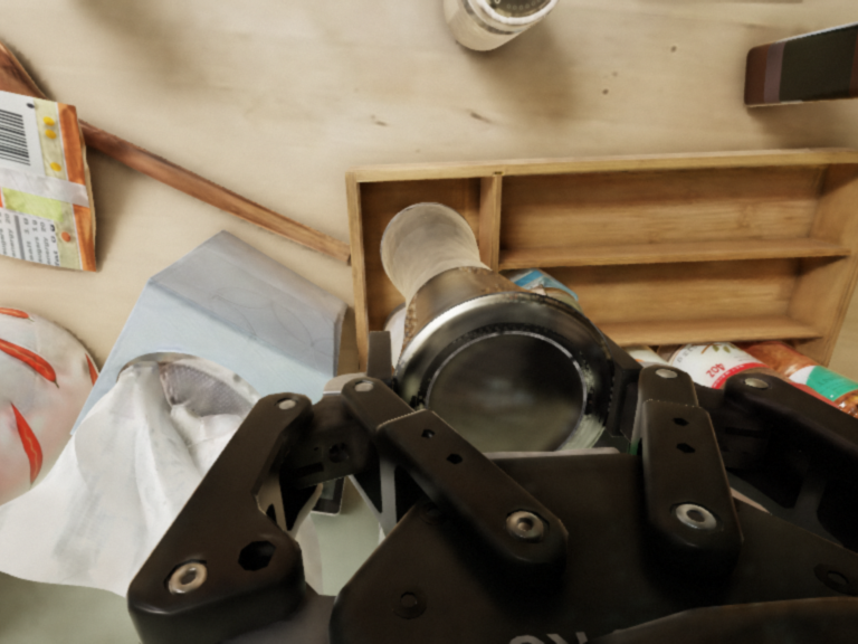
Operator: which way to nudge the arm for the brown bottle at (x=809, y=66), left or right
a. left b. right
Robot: b
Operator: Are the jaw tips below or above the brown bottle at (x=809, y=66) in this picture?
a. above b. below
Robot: b
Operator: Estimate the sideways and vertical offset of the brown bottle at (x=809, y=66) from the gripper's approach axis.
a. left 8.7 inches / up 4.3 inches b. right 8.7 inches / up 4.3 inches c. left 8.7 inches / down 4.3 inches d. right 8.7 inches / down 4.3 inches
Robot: b
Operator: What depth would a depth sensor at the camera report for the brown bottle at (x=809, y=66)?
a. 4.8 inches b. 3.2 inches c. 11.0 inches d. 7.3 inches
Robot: c
